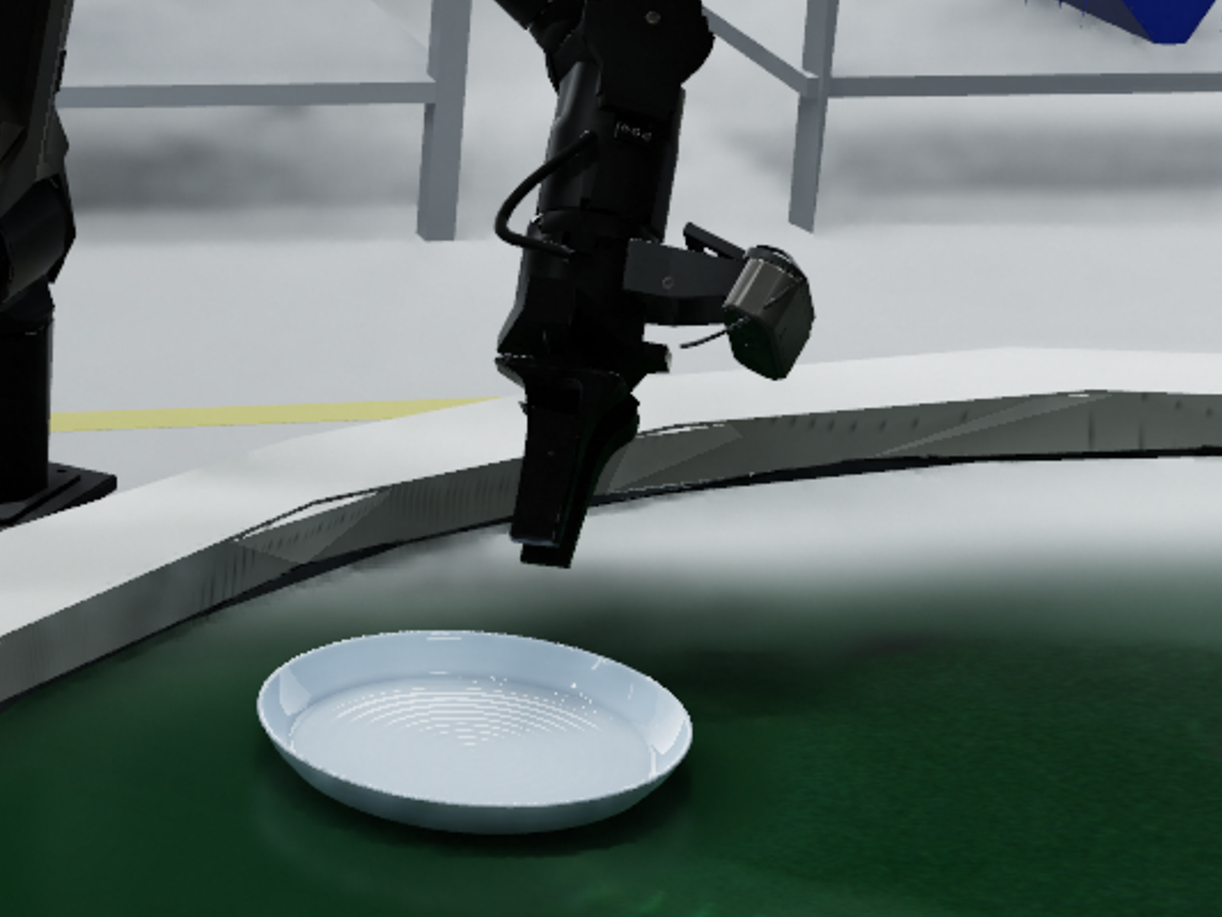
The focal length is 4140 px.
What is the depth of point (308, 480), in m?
1.914
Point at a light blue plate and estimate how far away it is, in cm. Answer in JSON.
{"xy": [445, 766], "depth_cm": 169.7}
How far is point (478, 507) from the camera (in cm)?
196.0
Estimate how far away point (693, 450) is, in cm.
203.1
